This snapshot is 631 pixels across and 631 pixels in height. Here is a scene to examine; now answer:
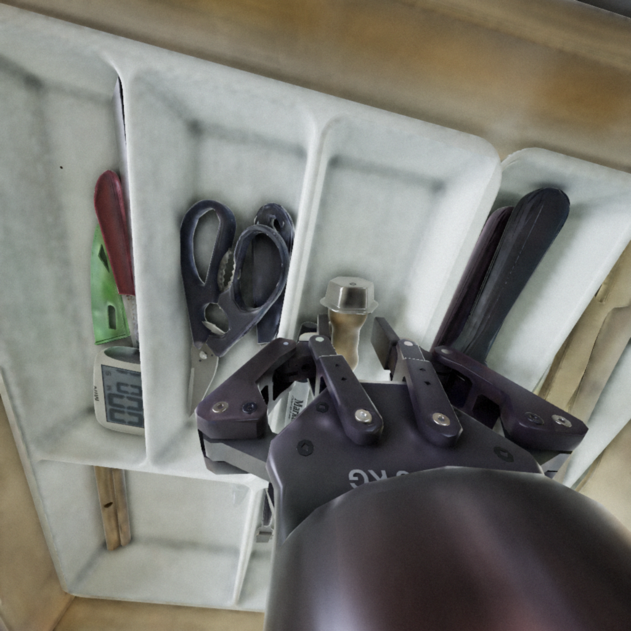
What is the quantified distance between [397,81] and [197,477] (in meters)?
0.294

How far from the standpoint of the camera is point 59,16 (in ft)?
0.321

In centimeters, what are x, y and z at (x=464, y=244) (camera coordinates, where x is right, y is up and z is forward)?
(8.7, 4.1, 13.0)

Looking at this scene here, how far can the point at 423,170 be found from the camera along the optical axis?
146 millimetres

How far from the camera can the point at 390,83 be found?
9.6 centimetres

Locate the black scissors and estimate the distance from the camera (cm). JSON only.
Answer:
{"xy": [210, 337], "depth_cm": 17.9}

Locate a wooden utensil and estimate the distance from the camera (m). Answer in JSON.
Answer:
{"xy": [110, 519], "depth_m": 0.265}

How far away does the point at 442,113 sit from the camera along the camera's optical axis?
108 mm

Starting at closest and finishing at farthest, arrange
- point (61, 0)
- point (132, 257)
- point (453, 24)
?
1. point (453, 24)
2. point (61, 0)
3. point (132, 257)

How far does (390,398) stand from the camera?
0.088 m

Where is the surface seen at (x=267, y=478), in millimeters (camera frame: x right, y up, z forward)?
(-15, -52, 71)

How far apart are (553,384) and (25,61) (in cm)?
39.6

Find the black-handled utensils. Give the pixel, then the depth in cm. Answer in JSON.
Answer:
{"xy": [509, 270], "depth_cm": 14.8}

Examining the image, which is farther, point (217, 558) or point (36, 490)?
point (217, 558)

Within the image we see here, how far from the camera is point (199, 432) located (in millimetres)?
77

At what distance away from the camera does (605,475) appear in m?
0.198

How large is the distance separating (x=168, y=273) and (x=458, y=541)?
0.606 feet

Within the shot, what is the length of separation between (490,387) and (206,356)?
193 mm

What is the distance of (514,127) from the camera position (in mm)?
107

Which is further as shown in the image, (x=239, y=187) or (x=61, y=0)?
(x=239, y=187)
